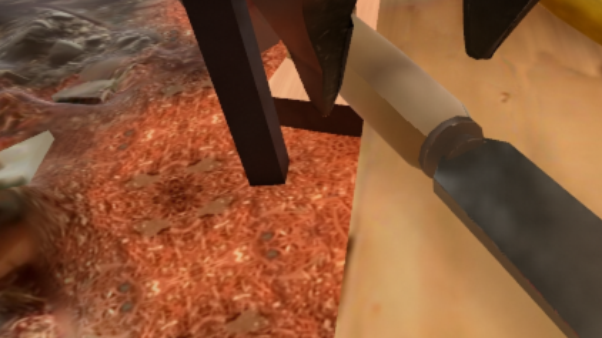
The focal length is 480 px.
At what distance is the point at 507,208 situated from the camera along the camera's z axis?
139mm

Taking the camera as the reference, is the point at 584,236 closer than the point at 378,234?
Yes

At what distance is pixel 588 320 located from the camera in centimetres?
10.9

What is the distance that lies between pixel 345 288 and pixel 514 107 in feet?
0.38

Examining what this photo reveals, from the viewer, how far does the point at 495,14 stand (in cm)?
18.7

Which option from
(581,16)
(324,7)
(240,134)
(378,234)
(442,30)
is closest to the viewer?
(324,7)

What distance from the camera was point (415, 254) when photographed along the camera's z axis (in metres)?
0.15

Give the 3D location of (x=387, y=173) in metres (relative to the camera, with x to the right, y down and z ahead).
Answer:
(0.034, 0.002, 0.186)

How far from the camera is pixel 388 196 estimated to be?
0.579 feet

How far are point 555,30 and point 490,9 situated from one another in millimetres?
81

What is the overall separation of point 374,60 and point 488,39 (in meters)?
0.05

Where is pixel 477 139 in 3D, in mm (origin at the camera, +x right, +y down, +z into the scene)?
(60, -10, 156)

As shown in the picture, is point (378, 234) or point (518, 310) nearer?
point (518, 310)

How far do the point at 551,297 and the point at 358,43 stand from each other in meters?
0.13

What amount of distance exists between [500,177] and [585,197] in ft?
0.12

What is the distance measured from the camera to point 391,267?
0.15 meters

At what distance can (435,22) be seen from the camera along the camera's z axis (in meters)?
0.28

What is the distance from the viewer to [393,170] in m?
0.19

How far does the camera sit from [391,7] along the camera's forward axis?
301mm

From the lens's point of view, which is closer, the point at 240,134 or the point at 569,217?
the point at 569,217

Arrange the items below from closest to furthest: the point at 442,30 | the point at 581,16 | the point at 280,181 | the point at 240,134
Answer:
the point at 581,16 < the point at 442,30 < the point at 240,134 < the point at 280,181

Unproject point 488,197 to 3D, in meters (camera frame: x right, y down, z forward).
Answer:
(0.059, 0.009, 0.143)
